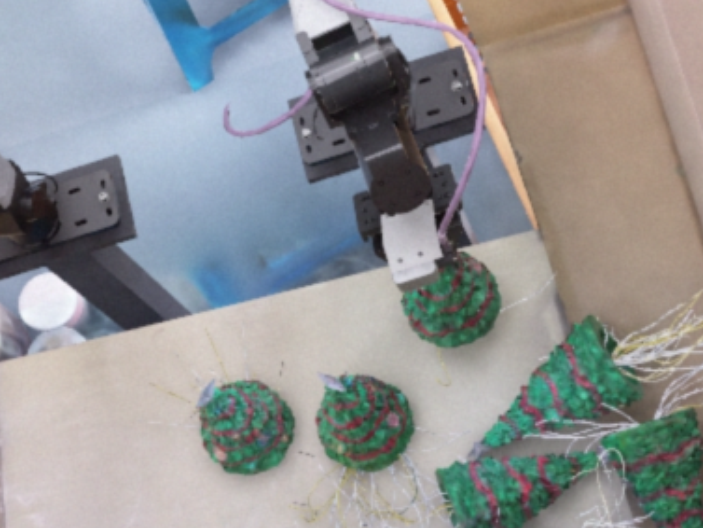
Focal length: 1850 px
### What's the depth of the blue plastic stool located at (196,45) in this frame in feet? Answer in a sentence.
Its depth is about 9.5 feet.

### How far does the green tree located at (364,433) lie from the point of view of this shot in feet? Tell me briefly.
Maybe 6.3 feet.

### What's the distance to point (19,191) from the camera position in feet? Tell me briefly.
About 6.6 feet.

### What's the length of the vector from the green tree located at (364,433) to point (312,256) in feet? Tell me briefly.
Best guess: 3.1 feet.

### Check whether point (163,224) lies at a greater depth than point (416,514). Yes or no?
yes

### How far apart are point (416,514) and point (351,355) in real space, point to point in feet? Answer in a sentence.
It's about 0.6 feet.

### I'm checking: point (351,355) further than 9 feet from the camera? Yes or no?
no

